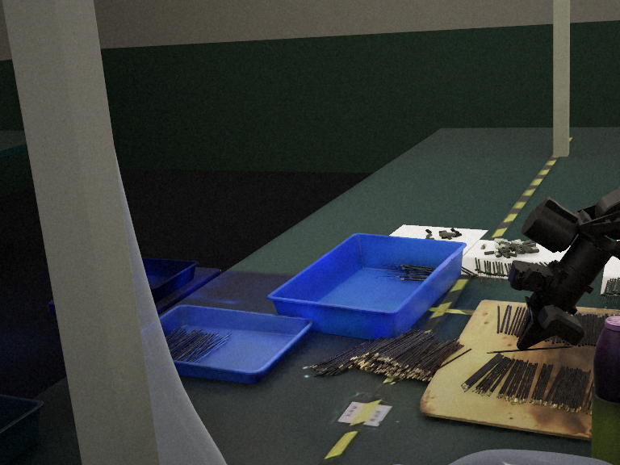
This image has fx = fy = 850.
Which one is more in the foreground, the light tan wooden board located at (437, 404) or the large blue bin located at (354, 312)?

The light tan wooden board.

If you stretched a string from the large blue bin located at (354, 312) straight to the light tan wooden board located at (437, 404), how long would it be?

0.30 m.

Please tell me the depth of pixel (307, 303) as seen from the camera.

1.53 m.

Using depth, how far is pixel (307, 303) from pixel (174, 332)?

0.26 m.

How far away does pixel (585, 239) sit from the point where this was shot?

1.25 m.

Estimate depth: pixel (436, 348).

1.42 m.

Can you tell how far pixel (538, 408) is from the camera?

1.20 m.

